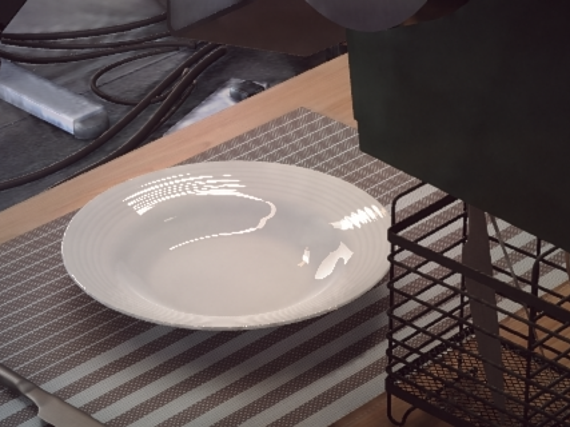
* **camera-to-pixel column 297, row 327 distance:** 118.5 centimetres
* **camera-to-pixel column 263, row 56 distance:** 303.7 centimetres
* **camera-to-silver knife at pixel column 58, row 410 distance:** 110.1 centimetres
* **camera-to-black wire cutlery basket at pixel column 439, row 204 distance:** 106.0 centimetres
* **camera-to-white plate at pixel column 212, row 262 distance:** 123.9 centimetres
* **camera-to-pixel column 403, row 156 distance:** 59.2 centimetres
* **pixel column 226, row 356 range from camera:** 115.7 centimetres
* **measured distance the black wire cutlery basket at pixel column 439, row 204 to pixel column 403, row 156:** 47.2 centimetres
